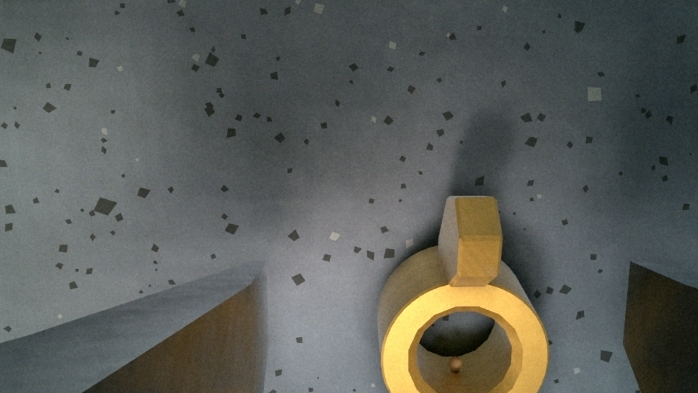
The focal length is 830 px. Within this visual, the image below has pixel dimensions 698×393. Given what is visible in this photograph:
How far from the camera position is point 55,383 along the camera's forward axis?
0.046m

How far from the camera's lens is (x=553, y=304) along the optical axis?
124 millimetres

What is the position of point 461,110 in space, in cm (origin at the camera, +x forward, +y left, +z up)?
(11.6, -1.6, 1.2)

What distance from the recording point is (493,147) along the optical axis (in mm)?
117

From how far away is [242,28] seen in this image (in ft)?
0.371

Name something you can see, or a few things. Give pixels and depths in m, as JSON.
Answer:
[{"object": "nut", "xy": [509, 346], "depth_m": 0.111}]

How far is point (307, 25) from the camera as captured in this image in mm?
113

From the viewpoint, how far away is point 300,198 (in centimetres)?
11.9

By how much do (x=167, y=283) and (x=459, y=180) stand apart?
0.149ft

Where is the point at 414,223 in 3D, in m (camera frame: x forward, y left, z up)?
(0.120, -0.009, -0.004)

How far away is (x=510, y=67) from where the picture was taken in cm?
11.4

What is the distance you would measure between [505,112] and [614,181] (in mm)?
19

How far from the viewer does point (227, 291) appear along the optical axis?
73 mm

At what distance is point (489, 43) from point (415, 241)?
30 mm

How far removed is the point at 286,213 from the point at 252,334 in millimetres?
42
